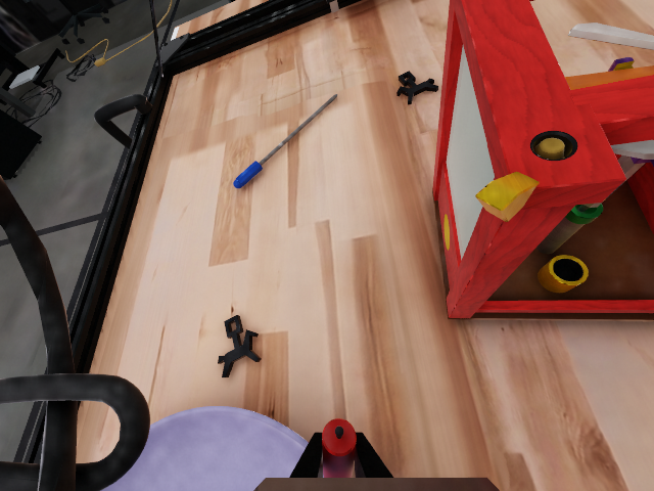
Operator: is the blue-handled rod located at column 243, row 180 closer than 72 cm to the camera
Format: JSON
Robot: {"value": true}
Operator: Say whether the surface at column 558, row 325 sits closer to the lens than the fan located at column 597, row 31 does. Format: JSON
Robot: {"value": false}
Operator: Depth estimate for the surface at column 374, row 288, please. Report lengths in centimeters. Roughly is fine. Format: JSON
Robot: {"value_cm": 23}
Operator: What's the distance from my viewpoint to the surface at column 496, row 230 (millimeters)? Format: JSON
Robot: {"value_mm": 79}
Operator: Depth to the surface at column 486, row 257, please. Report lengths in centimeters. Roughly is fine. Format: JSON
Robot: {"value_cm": 9}
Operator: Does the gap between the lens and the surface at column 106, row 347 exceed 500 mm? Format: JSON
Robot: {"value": false}
